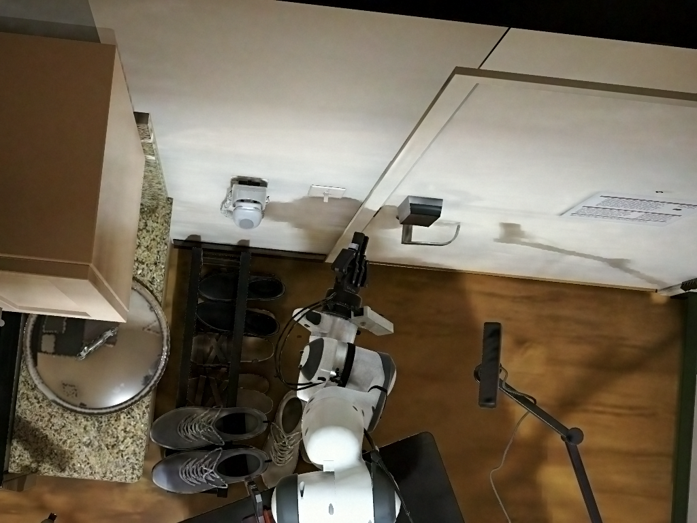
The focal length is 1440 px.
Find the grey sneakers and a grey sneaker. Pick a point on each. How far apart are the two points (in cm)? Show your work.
Grey sneakers: at (220, 426), depth ≈ 363.0 cm
Grey sneaker: at (219, 467), depth ≈ 361.8 cm
Difference across the image ≈ 10.1 cm
Depth difference = 363.0 - 361.8 = 1.2 cm
Distance = √(difference across the image² + depth difference²) = √(10.1² + 1.2²) = 10.2 cm
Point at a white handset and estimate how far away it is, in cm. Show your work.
Location: (251, 211)
Edge pixels: (232, 215), (262, 215)
Span in pixels = 262 - 232 = 30 px
True span ≈ 5.7 cm
Distance from the camera = focal length · true span / span in pixels = 1440 · 5.7 / 30 = 273.6 cm
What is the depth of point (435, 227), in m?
3.288
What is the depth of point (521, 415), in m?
4.064
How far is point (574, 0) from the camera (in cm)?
165.0
